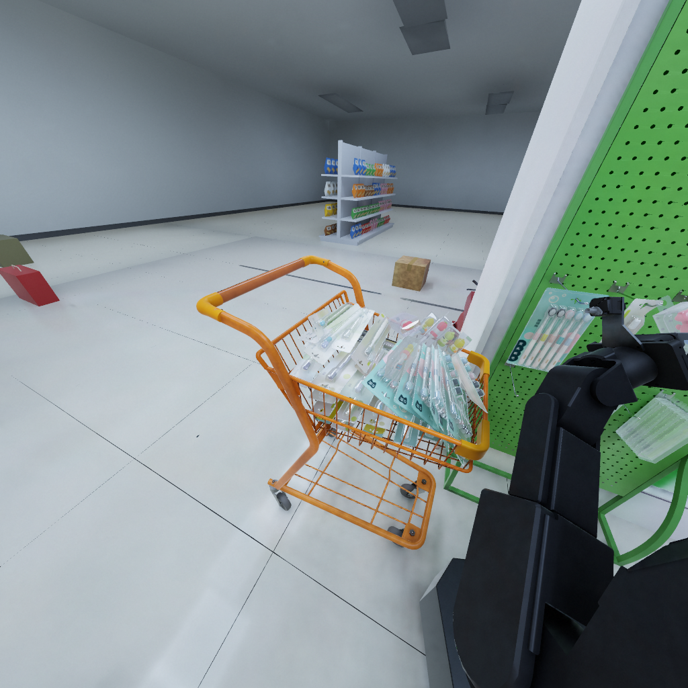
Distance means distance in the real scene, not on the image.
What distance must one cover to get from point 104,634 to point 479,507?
3.769ft

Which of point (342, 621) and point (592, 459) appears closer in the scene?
point (592, 459)

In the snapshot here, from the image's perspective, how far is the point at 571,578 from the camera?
0.23 meters

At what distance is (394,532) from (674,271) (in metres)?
1.08

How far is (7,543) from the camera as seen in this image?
859 mm

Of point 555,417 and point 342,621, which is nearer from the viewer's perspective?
point 555,417

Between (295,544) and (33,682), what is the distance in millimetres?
702

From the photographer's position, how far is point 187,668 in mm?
655

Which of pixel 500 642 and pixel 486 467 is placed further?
pixel 486 467

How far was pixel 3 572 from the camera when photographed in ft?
2.62

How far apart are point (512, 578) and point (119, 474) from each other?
57.96 inches

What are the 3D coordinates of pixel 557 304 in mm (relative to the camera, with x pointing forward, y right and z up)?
(578, 515, 95)

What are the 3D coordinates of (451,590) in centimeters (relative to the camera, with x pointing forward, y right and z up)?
(62.0, 27.9, -63.7)

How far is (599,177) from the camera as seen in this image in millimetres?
537

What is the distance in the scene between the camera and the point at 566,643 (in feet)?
0.67

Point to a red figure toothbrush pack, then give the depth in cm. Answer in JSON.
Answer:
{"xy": [397, 324], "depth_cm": 60.2}

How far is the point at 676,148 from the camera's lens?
476 millimetres

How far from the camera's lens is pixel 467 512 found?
98.8cm

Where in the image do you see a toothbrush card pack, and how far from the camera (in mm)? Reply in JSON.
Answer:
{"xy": [377, 336], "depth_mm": 634}
